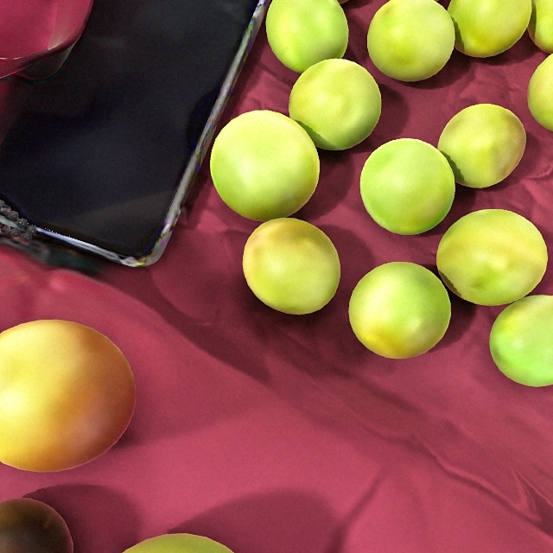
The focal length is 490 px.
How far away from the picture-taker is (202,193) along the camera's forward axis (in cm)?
19.3

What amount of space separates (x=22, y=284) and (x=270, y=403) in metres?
0.078

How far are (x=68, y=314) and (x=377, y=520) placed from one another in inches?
3.72

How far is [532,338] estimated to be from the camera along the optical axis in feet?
0.517

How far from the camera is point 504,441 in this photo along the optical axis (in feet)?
0.526

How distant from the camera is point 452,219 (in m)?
0.193

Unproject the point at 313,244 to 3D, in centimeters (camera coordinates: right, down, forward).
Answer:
(1.2, -1.0, 15.8)

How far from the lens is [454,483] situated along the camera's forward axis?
134mm

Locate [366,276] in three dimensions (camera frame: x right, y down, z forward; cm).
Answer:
(3.1, 0.0, 16.6)

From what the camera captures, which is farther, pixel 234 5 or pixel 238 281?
pixel 234 5

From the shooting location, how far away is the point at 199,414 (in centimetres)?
12.3

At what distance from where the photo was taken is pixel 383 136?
8.11 inches

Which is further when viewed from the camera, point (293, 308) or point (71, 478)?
point (293, 308)

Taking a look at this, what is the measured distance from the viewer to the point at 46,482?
0.104m

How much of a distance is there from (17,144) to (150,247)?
68 millimetres

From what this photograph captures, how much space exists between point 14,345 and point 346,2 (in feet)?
0.689

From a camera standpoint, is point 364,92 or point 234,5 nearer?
point 364,92
